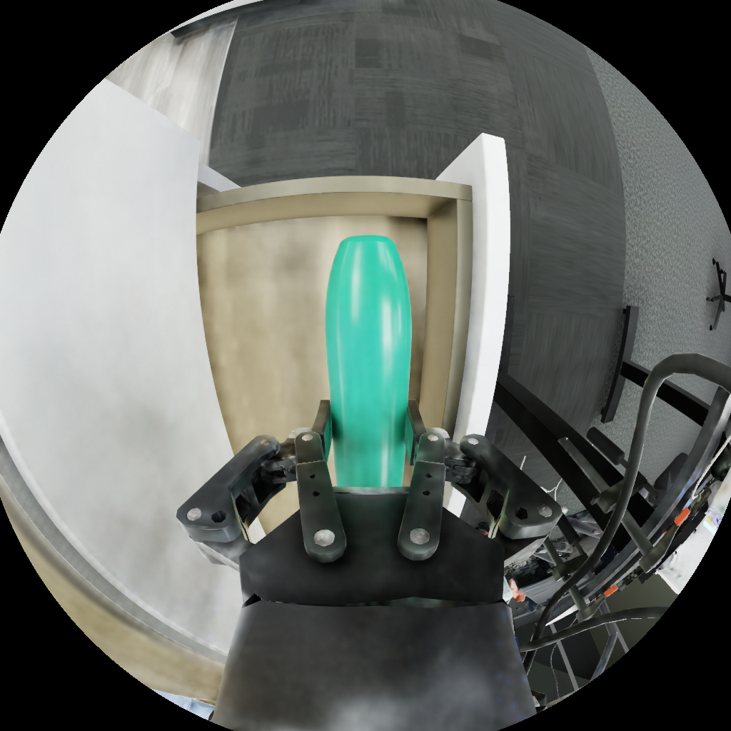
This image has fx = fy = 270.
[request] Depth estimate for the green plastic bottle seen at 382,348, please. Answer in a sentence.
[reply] The green plastic bottle seen at 382,348 is at a depth of 12.9 cm.
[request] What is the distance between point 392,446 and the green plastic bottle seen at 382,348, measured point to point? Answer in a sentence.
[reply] Going straight from point 392,446 to the green plastic bottle seen at 382,348 covers 5.9 cm.
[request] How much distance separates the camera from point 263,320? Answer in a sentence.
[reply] Looking through the camera, point 263,320 is about 25.9 cm away.
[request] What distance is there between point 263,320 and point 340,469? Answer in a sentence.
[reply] A string stretched from point 263,320 to point 340,469 would measure 17.4 cm.
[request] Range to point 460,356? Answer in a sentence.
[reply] The z-distance from the camera to point 460,356 is 19.3 cm.
